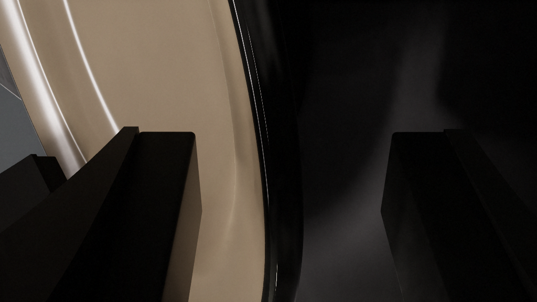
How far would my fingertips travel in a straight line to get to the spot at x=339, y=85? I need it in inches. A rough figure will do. 2
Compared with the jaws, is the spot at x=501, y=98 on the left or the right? right
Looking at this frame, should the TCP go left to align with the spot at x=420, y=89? No
